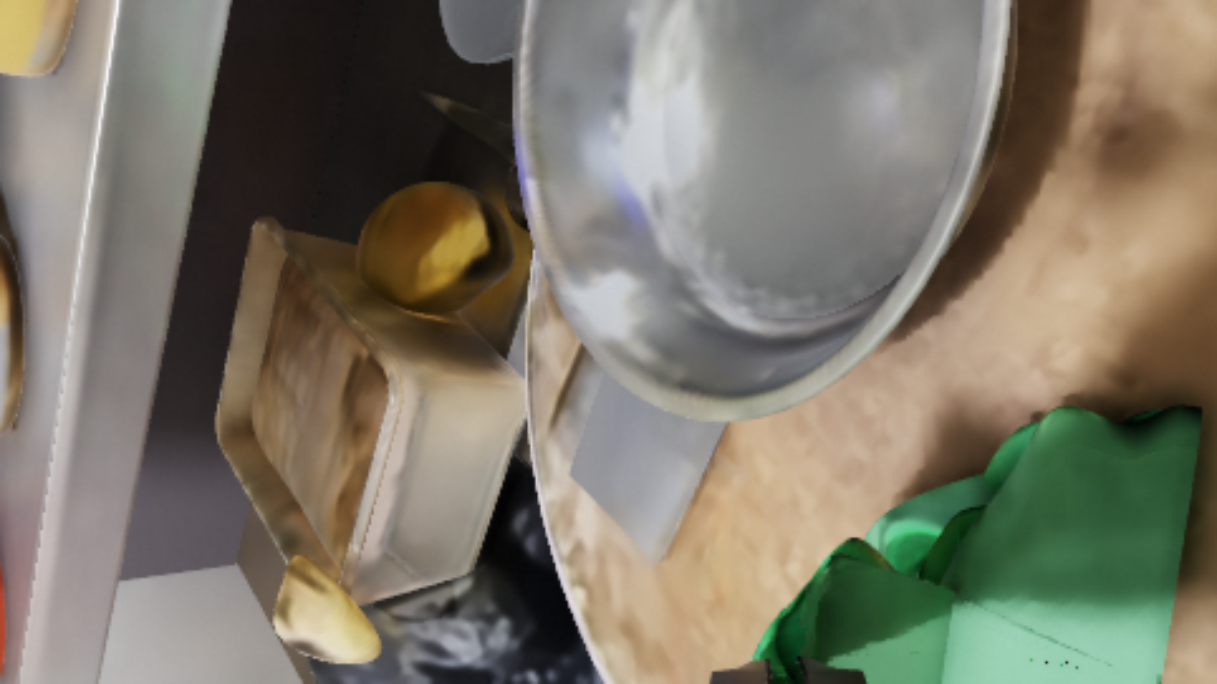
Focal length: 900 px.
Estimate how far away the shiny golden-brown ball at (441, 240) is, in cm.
54.3
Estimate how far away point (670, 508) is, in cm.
36.8
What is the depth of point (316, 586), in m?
0.462
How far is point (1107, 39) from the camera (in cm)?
25.3
